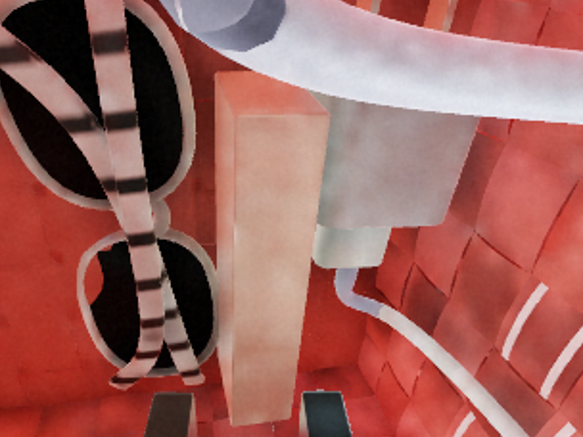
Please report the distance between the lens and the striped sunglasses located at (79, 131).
roughly 7.8 centimetres
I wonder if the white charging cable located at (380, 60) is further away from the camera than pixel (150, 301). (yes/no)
no
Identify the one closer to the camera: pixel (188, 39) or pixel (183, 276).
pixel (188, 39)
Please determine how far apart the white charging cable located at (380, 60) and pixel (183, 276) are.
roughly 9.9 centimetres
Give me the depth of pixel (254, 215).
roughly 8.3 centimetres
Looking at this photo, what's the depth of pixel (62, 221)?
roughly 10.1 centimetres
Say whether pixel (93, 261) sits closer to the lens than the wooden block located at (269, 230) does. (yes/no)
no
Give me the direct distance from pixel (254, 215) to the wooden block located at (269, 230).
roughly 0.4 centimetres
